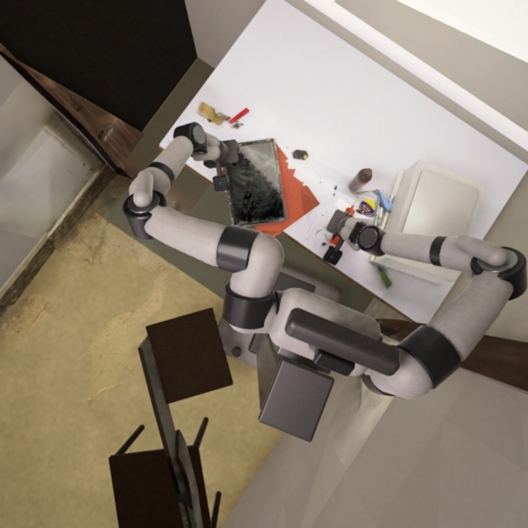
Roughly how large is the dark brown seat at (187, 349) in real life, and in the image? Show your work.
Real size ≈ 29.9 cm
Endpoints: (178, 316), (200, 394)
Size in pixels = √((200 - 178)² + (394 - 316)²) = 81 px
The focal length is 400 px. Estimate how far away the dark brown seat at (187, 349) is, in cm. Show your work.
Depth = focal length × real size / size in pixels = 400 × 29.9 / 81 = 147.7 cm
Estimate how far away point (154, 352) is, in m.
1.503
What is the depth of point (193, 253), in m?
0.750
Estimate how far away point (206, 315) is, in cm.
152.0
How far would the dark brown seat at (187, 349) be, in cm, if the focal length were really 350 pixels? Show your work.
Depth = focal length × real size / size in pixels = 350 × 29.9 / 81 = 129.2 cm
